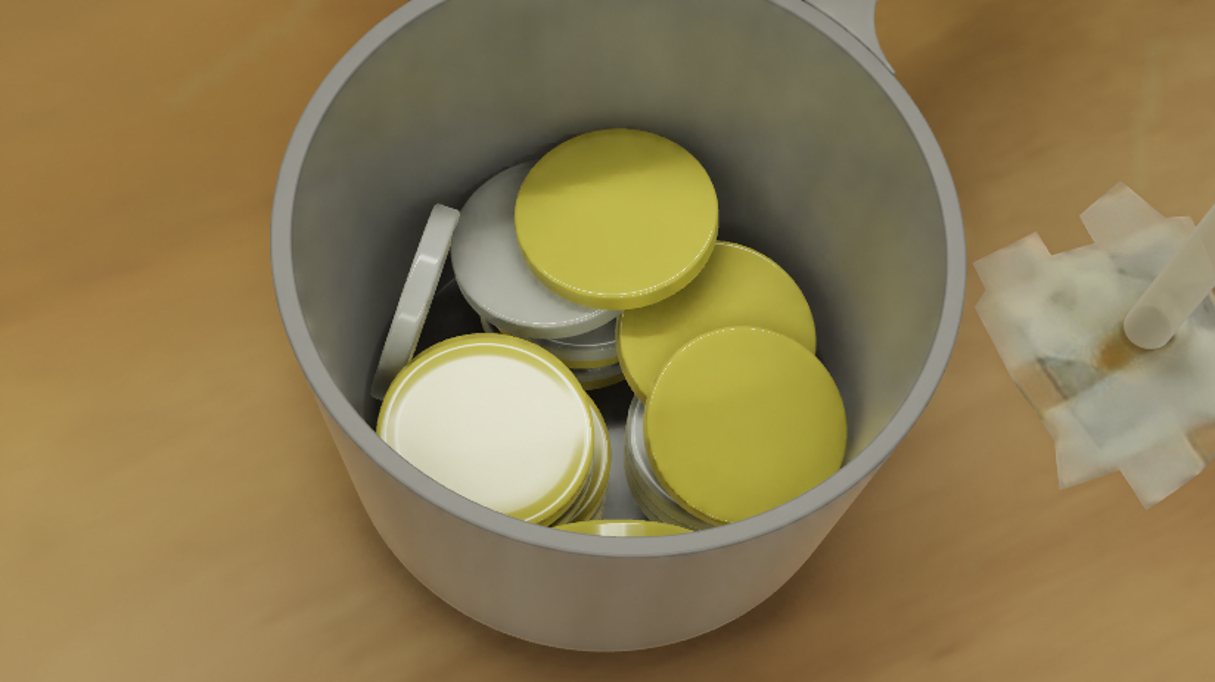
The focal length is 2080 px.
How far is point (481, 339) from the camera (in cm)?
28.2
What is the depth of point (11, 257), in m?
0.308
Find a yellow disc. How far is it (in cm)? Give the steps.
Position in the image: (580, 230)
Edge pixels: (514, 219), (718, 219)
Span in pixels = 718 - 514 = 204 px
Physical span ≈ 2.9 cm
Depth = focal length · physical span / span in pixels = 2080 · 2.9 / 204 = 29.6 cm
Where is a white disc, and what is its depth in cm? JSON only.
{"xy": [438, 224], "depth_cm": 28.5}
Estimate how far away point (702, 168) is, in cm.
29.7
